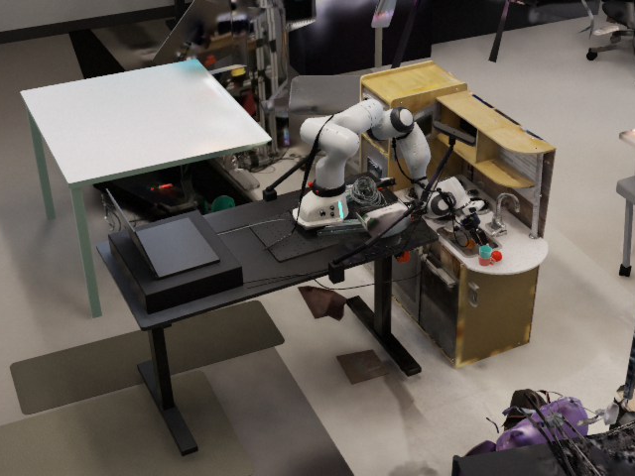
the door near 439,288 depth (from camera) (centimeters): 438
farther from viewpoint point 551,271 vs the laptop near 186,251: point 551,271
point 88,361 observed depth (centimeters): 450
dist the door near 439,288 to the coiled grey cable near 370,184 (centimeters): 54
point 223,298 to point 506,327 straight line (centimeters): 138
